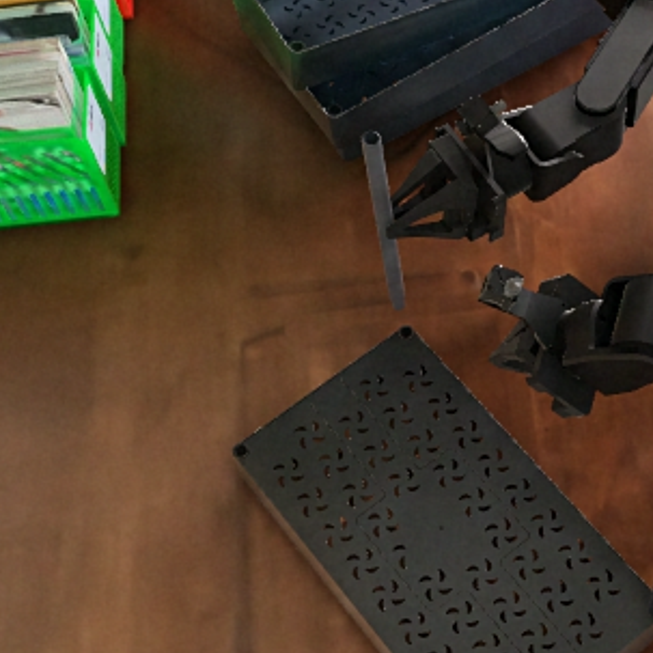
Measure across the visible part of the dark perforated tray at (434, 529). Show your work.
Physical size ~ 22.7 cm
Edge pixels: (353, 619), (541, 469)
Size in the image = sqrt((541 - 353)**2 + (619 - 469)**2) = 241 px
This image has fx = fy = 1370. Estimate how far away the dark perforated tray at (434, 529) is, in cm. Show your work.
Depth = focal length * physical size / size in the image = 1370 * 22.7 / 241 = 129.0 cm
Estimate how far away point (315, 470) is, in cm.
133.1
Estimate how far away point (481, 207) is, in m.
1.28
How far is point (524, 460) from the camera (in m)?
1.33
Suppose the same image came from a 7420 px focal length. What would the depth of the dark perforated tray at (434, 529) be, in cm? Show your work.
Depth = focal length * physical size / size in the image = 7420 * 22.7 / 241 = 698.9 cm
